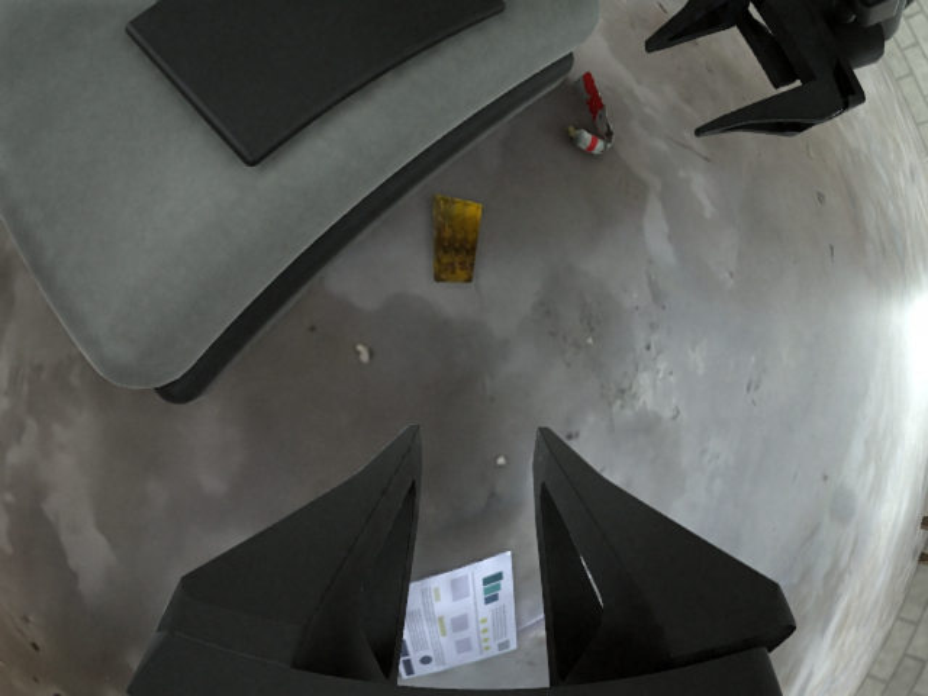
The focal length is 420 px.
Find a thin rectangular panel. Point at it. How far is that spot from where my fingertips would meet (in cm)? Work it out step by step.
Where the fingertips would meet: at (478, 443), depth ~ 11.2 cm
Thin rectangular panel: at (461, 228), depth ~ 40.8 cm
Forward = object depth - fingertip depth = 40.8 - 11.2 = 29.6 cm
Right of the fingertips ~ -0.6 cm
Down from the fingertips ~ -14.4 cm
Total distance = sqrt(forward**2 + right**2 + down**2) = sqrt(29.6**2 + (-0.6)**2 + (-14.4)**2) = 32.9 cm
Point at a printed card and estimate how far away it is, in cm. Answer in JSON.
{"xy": [474, 606], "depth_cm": 40.1}
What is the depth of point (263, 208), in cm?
18.3
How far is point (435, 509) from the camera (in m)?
0.40
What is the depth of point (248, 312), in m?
0.26
